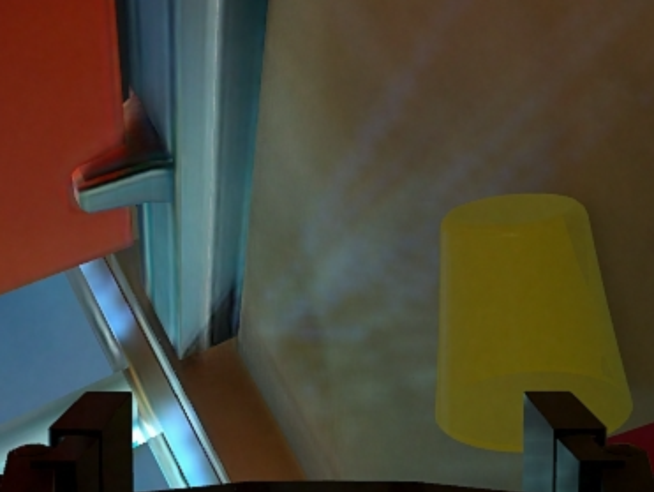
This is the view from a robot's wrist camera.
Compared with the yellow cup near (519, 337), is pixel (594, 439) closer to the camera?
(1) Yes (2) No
1
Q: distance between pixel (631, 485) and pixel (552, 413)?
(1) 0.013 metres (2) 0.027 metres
2
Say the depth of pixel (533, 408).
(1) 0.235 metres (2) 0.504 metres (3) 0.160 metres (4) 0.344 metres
3
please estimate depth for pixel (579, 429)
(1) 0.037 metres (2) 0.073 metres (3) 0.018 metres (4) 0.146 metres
4
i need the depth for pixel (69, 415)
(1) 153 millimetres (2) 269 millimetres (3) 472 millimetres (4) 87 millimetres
1
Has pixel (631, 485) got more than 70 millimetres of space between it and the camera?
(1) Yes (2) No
1
